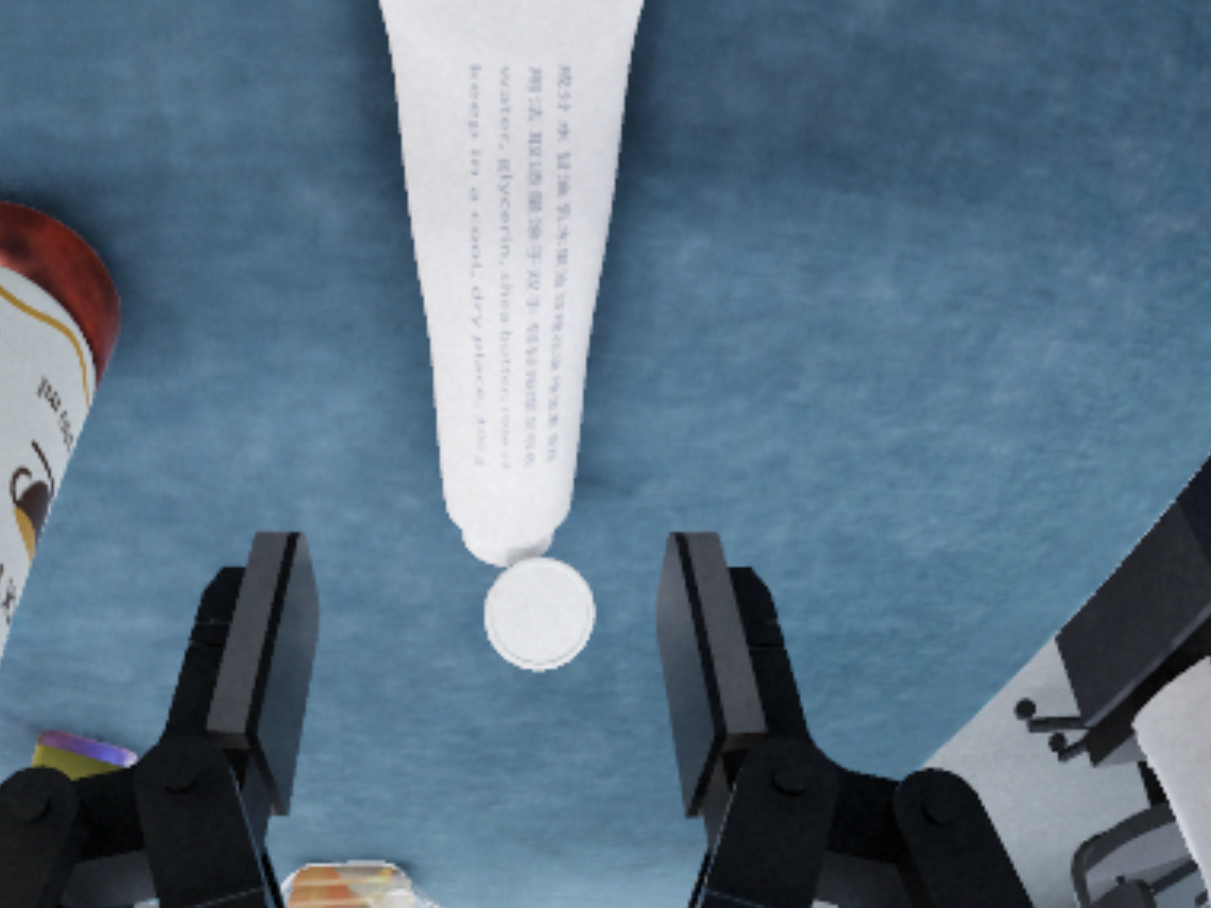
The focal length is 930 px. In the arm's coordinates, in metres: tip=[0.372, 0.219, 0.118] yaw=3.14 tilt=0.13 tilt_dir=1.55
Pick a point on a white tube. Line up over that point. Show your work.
White tube: pixel (524, 122)
Going straight down, the gripper lands at: (490, 254)
Error right in the image ≈ 0.006 m
Error up in the image ≈ 0.029 m
Image right, in the arm's axes = (cos(yaw), sin(yaw)) = (cos(3.14), sin(3.14)) = (-1.000, 0.002)
Image up, in the arm's axes = (-sin(yaw), cos(yaw)) = (-0.002, -1.000)
Move = error right · image right + error up · image up = 0.006 · (-1.000, 0.002) + 0.029 · (-0.002, -1.000) = (-0.006, -0.029) m
Goal = tip + move = (0.372, 0.219) + (-0.006, -0.029) = (0.366, 0.190) m
Length of the move = √((-0.006)² + (-0.029)²) = 0.030 m
Lined up already (within 0.02 m)? 0.030 ≥ 0.02, so no
